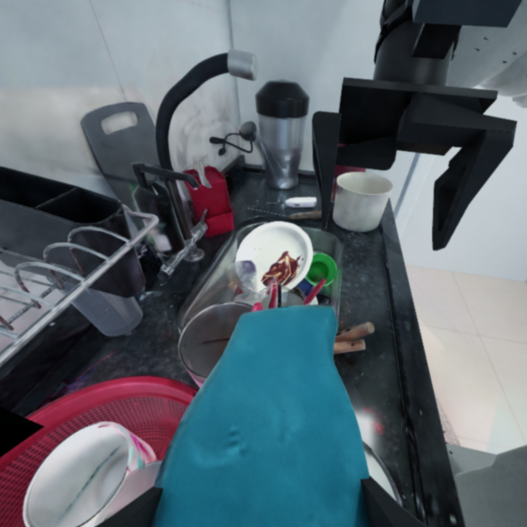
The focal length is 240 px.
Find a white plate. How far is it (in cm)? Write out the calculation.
Position in the image: (283, 259)
Endpoints: (235, 258), (312, 258)
Size in pixels = 312 - 235 = 77 px
Physical size ≈ 22.4 cm
Depth = focal length · physical size / size in pixels = 240 · 22.4 / 77 = 69.8 cm
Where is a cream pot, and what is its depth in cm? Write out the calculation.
Position in the image: (368, 203)
Endpoints: (335, 199), (385, 204)
Size in pixels = √((385 - 335)² + (204 - 199)²) = 50 px
Physical size ≈ 13.9 cm
Depth = focal length · physical size / size in pixels = 240 · 13.9 / 50 = 66.7 cm
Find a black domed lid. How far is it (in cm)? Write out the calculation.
Position in the image: (277, 99)
Endpoints: (255, 98), (309, 98)
Size in pixels = 309 - 255 = 54 px
Physical size ≈ 16.7 cm
Depth = focal length · physical size / size in pixels = 240 · 16.7 / 54 = 74.2 cm
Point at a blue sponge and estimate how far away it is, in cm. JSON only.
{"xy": [255, 409], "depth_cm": 10.6}
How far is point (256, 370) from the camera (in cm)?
12.2
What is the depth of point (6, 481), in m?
0.230
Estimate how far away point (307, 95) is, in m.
0.730
